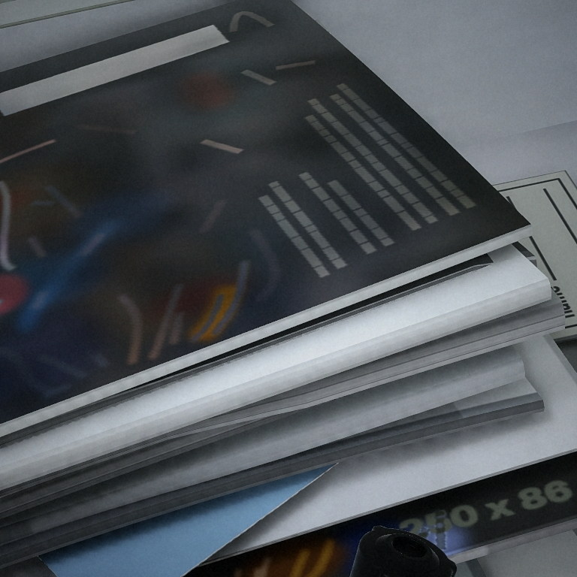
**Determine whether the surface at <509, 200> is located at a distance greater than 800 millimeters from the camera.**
No.

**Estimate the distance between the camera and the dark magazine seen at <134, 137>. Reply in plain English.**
In this image, the depth of the dark magazine seen at <134, 137> is roughly 442 millimeters.

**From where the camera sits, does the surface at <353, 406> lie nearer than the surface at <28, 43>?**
Yes.

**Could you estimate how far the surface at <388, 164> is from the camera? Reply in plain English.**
From where the picture was taken, the surface at <388, 164> is about 399 millimeters away.

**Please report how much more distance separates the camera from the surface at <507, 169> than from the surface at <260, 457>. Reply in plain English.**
From the camera, the surface at <507, 169> is more distant than the surface at <260, 457> by 228 millimeters.

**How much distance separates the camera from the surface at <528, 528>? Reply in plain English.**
The camera sees the surface at <528, 528> at a depth of 375 millimeters.

